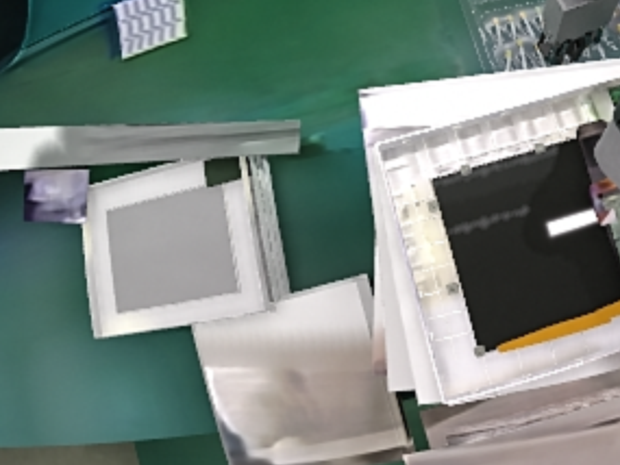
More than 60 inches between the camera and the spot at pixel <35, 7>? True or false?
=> false
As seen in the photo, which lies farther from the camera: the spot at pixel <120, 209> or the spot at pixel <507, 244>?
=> the spot at pixel <120, 209>
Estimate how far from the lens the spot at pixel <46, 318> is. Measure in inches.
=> 39.6 inches
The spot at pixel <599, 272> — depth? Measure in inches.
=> 18.6 inches
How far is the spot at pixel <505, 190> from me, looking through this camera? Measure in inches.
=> 19.7 inches
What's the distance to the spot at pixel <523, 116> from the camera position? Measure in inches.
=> 20.0 inches
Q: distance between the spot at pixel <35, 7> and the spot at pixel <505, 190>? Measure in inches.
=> 45.3 inches
